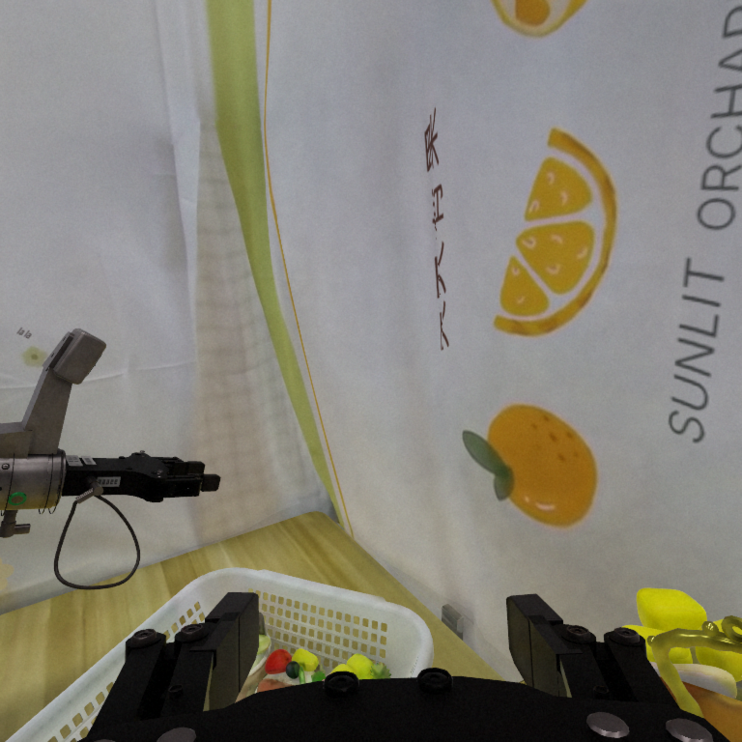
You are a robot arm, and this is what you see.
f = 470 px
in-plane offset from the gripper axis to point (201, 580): 183 millimeters to the left, then 113 millimeters down.
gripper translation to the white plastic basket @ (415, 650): 37 millimeters to the right, then 148 millimeters down, then 300 millimeters forward.
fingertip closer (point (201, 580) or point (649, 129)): Point (649, 129).
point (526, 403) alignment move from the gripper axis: 116 millimeters to the right, then 69 millimeters up.
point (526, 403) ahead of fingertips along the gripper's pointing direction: 221 millimeters.
